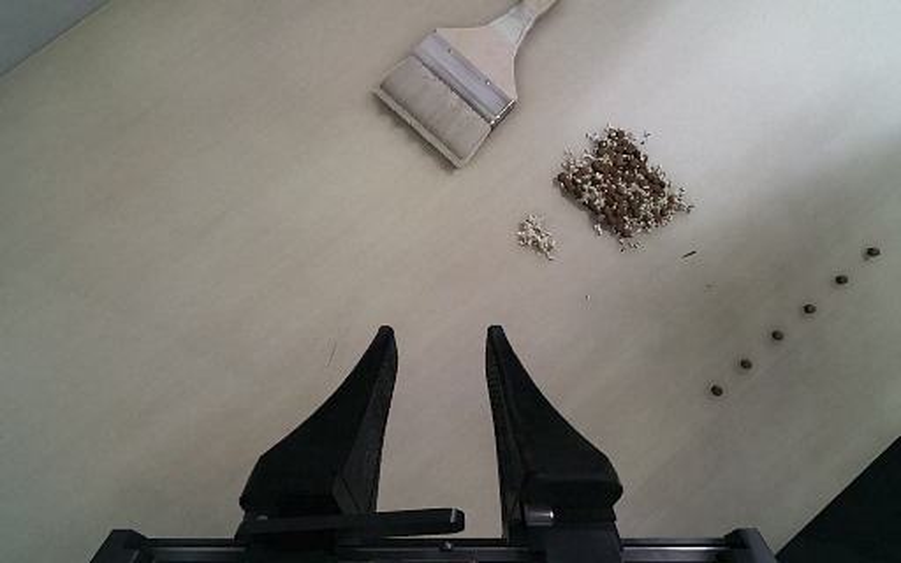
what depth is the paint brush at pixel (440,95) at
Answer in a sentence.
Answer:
It's about 25.4 cm away.
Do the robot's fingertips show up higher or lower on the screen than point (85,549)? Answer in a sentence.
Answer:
In the photo, the robot's fingertips appear higher than point (85,549).
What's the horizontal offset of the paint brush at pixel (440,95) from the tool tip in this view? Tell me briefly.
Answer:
For the paint brush at pixel (440,95): 0.4 cm left.
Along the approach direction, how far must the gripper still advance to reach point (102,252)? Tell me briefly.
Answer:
Around 11.8 cm to go.
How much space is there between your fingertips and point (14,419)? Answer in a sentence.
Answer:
That's about 36.1 cm.
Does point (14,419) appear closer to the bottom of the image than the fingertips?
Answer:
Yes.
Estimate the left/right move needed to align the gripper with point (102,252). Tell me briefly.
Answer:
27.9 cm left to line up with point (102,252).
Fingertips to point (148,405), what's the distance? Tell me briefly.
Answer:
26.7 cm.
